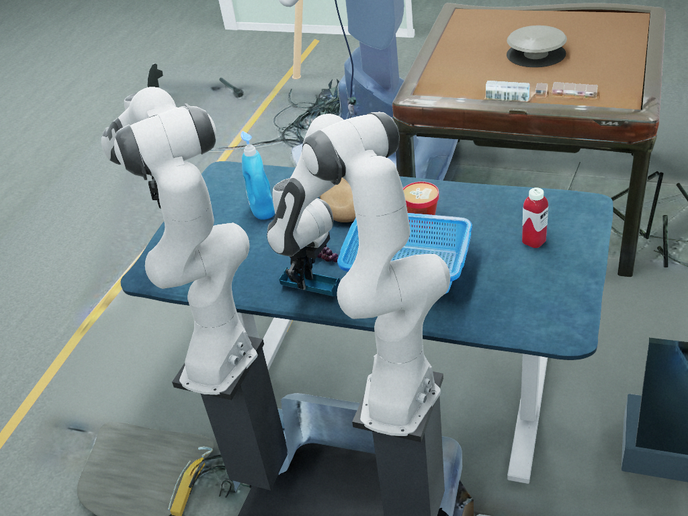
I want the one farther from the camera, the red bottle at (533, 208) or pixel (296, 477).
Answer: Pixel (296, 477).
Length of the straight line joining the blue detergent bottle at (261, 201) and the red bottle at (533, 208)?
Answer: 2.8 feet.
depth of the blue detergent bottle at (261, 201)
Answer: 8.5 feet.
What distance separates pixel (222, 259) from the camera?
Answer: 6.4 feet.
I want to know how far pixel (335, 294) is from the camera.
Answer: 7.6 feet.
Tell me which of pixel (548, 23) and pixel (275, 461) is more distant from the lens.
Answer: Pixel (548, 23).
